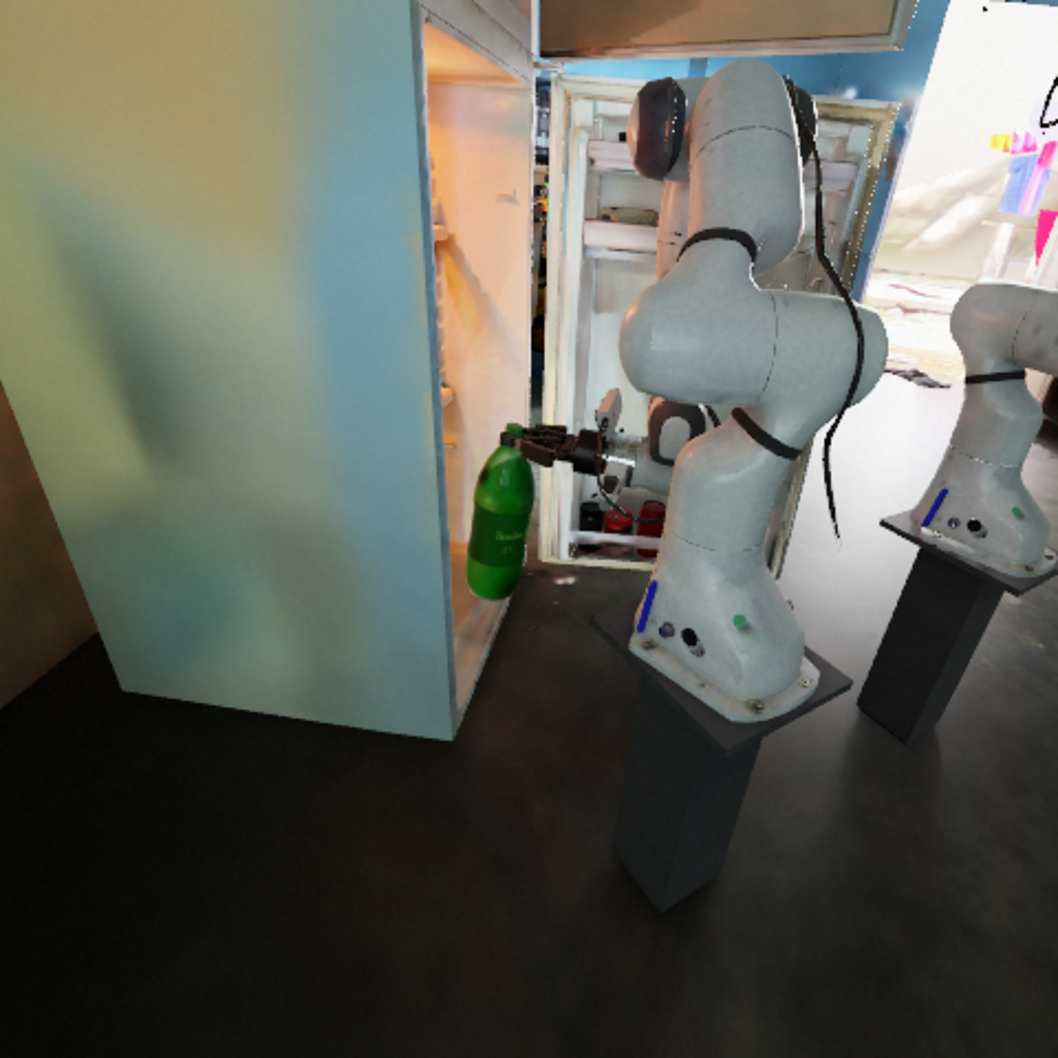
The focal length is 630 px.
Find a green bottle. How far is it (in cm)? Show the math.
Pixel: (516, 494)
Endpoints: (471, 518), (528, 528)
Apparent size = sqrt((528 - 471)**2 + (528 - 518)**2) = 58 px
True size ~ 10.1 cm
Distance from the camera = focal length * true size / apparent size = 630 * 10.1 / 58 = 109.7 cm
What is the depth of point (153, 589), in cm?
99.3
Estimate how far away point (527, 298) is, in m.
1.269
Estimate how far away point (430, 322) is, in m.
0.752
